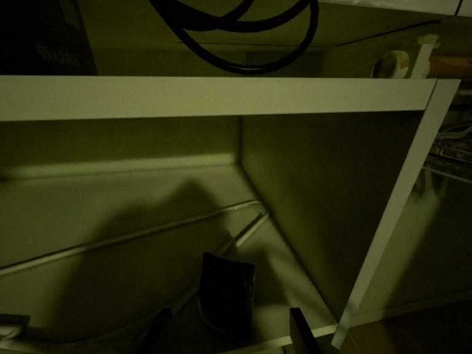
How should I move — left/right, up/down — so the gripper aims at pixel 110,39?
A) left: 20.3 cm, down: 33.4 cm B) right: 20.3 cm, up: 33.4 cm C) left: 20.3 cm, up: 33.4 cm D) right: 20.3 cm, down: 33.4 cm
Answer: C)
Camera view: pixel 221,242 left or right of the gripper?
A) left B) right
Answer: A)
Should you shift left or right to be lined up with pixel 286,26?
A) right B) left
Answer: A)
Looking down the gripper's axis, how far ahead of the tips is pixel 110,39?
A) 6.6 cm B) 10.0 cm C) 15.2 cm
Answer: C)
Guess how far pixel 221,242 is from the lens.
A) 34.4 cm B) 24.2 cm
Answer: B)
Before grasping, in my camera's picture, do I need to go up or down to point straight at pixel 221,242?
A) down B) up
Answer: B)
